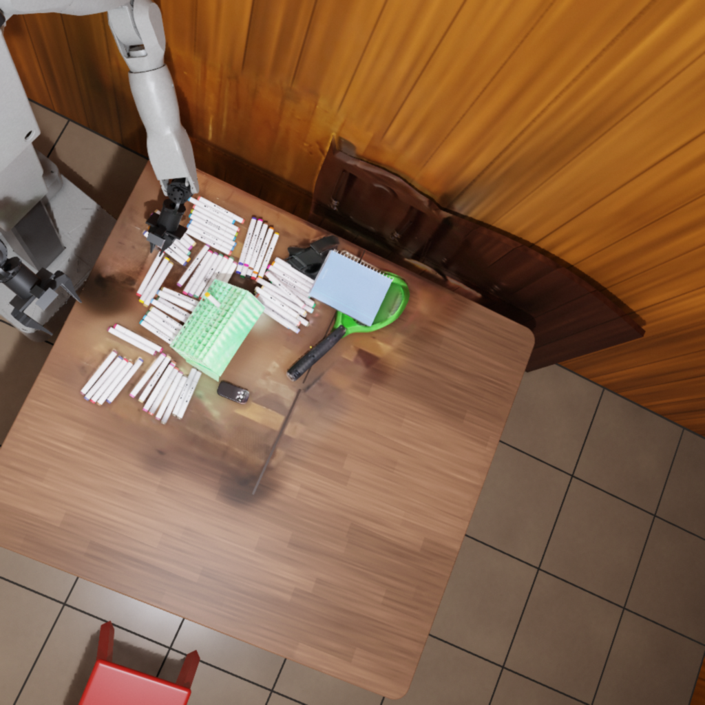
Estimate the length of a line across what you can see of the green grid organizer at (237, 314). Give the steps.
True span ~ 25.6 cm
Opposite edges: (192, 365), (242, 288)
Span in the image = sqrt((242 - 192)**2 + (365 - 288)**2) = 92 px
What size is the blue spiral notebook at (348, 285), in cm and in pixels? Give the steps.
True span ~ 21.0 cm
Opposite edges: (319, 271), (381, 302)
Span in the image = sqrt((381 - 319)**2 + (302 - 271)**2) = 69 px
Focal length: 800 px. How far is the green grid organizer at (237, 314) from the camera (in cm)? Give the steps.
Depth = focal length * true span / span in the image = 800 * 25.6 / 92 = 222.6 cm
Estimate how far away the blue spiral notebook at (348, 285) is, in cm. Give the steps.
Depth = focal length * true span / span in the image = 800 * 21.0 / 69 = 243.5 cm
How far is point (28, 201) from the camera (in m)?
2.141
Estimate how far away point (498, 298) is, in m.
2.736
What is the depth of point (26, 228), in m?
2.315
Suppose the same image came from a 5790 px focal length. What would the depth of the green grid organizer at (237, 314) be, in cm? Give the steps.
Depth = focal length * true span / span in the image = 5790 * 25.6 / 92 = 1611.1 cm
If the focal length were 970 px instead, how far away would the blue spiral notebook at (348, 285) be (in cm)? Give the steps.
Depth = focal length * true span / span in the image = 970 * 21.0 / 69 = 295.2 cm
